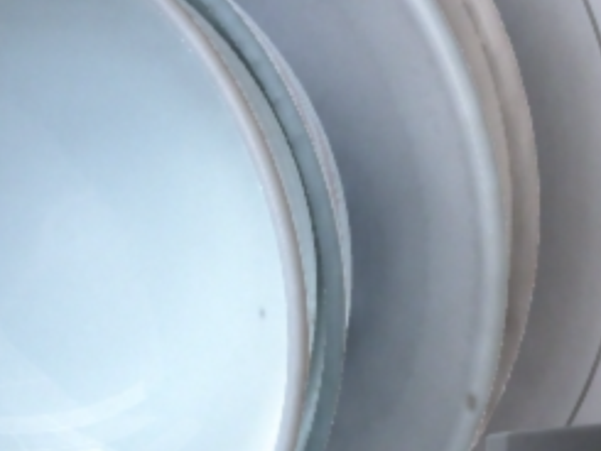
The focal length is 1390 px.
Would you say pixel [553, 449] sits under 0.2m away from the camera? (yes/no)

yes

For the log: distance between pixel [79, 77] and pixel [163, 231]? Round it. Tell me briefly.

Just about 0.03m.

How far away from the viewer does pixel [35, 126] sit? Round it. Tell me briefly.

About 0.23m.

